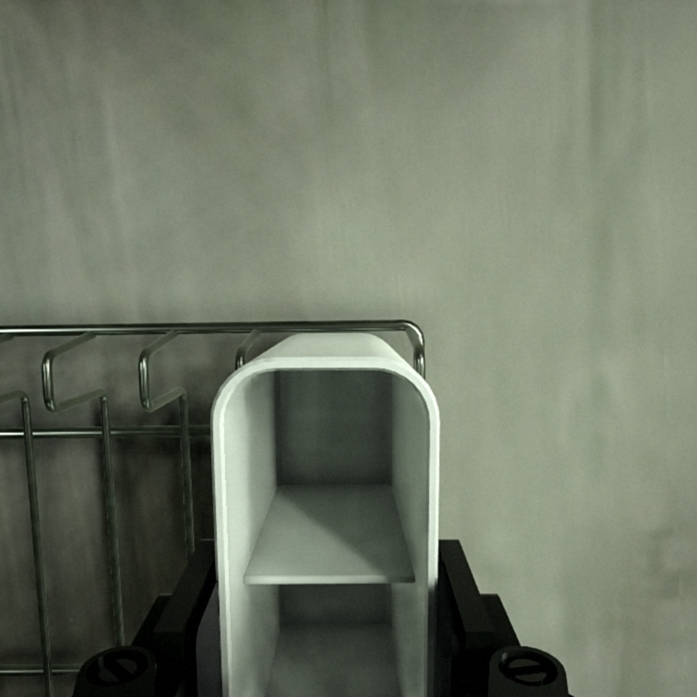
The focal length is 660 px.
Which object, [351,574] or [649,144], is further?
[649,144]

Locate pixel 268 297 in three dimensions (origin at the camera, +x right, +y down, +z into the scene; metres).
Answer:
(-0.027, -0.017, 0.224)

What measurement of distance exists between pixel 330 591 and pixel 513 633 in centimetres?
10.1

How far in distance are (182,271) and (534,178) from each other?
122 mm

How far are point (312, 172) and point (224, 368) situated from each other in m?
0.073

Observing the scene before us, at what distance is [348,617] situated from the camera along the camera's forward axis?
21.7cm

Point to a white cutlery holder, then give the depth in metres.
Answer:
(367, 569), 0.152 metres

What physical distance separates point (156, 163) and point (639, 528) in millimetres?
210

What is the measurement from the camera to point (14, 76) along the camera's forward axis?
0.215 metres

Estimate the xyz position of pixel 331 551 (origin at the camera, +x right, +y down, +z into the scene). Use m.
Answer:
(-0.004, 0.050, 0.162)

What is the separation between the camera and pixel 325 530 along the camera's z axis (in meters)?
0.174

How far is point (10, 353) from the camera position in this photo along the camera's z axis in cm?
22.7

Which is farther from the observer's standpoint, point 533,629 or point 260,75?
point 533,629

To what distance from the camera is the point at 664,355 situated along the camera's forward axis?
0.226m

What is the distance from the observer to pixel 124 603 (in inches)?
9.41

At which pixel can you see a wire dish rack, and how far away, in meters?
(376, 325), 0.202 meters

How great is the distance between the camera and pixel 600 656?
24.1 centimetres

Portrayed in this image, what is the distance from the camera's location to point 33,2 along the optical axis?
0.212m

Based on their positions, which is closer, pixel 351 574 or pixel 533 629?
pixel 351 574
